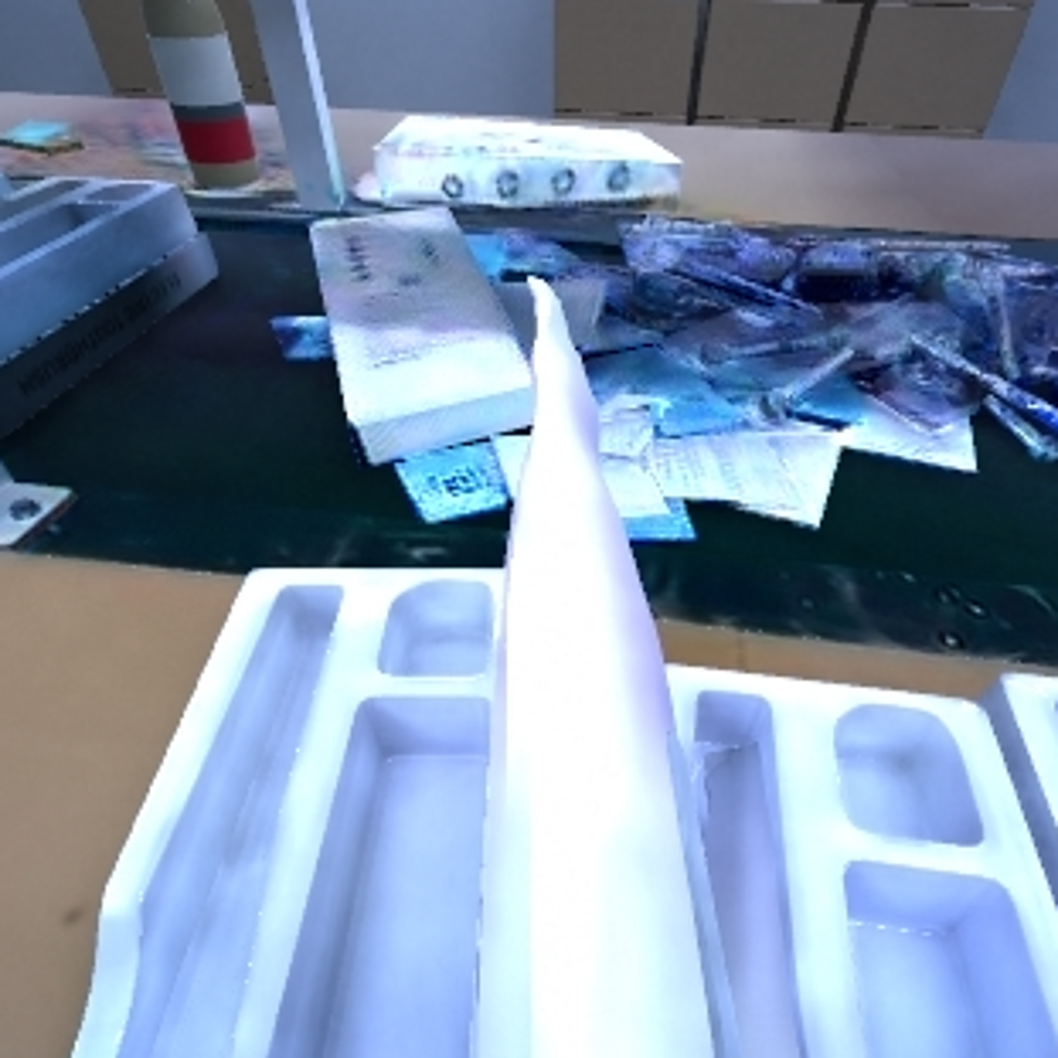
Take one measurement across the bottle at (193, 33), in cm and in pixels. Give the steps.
True size ≈ 6.7 cm
Edges: (150, 46), (224, 25)
Apparent size = √((224 - 150)² + (46 - 25)²) = 77 px
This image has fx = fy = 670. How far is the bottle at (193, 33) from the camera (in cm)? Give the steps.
Depth = focal length · true size / apparent size = 670 · 6.7 / 77 = 58.3 cm
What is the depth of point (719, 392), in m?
0.415
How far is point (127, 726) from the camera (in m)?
0.236
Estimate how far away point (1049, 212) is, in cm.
67.5
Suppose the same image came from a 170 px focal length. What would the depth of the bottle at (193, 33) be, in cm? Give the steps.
Depth = focal length · true size / apparent size = 170 · 6.7 / 77 = 14.8 cm
